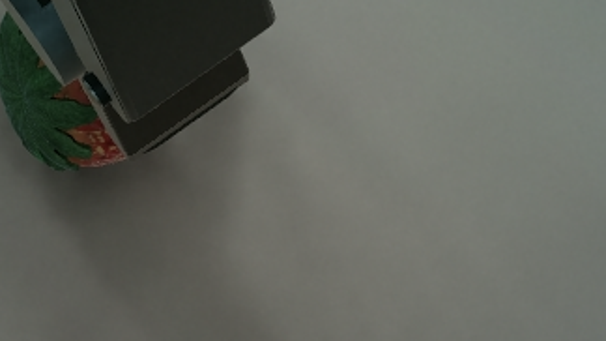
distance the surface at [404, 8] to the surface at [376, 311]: 57 millimetres
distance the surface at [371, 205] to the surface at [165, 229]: 35 millimetres
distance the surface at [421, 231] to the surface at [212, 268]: 35 millimetres
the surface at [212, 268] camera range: 502 millimetres
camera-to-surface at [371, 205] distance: 502 millimetres
